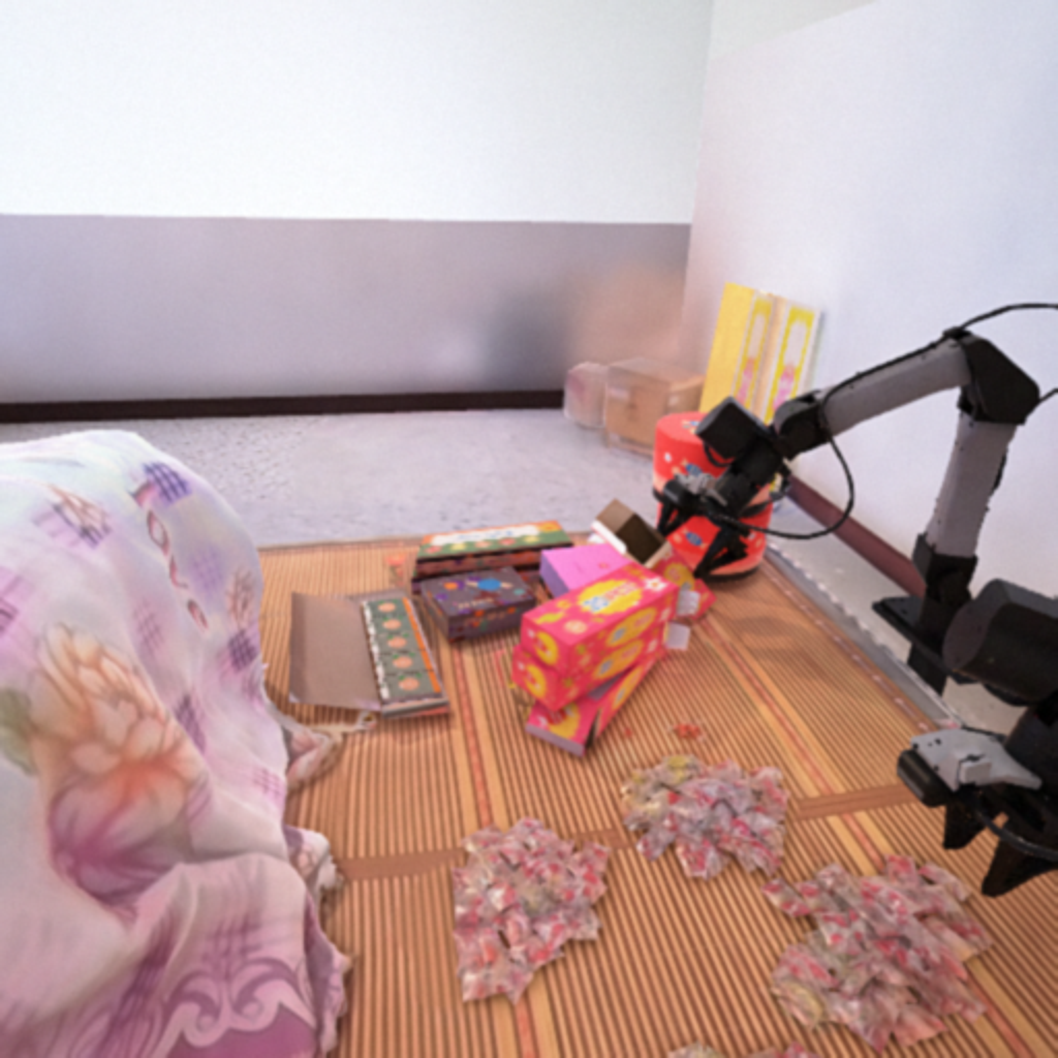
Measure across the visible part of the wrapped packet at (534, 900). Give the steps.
Actual span: about 3.9 cm
Edge pixels: (519, 876), (543, 914)
Span in the image = sqrt((543 - 519)^2 + (914 - 876)^2) = 45 px
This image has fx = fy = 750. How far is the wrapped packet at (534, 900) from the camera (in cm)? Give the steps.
Depth = focal length * actual span / span in the image = 750 * 3.9 / 45 = 65.0 cm
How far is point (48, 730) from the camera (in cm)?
43.5
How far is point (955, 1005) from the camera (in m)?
0.616
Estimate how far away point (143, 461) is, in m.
0.753
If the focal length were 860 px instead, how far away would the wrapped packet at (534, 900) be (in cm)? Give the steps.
Depth = focal length * actual span / span in the image = 860 * 3.9 / 45 = 74.5 cm
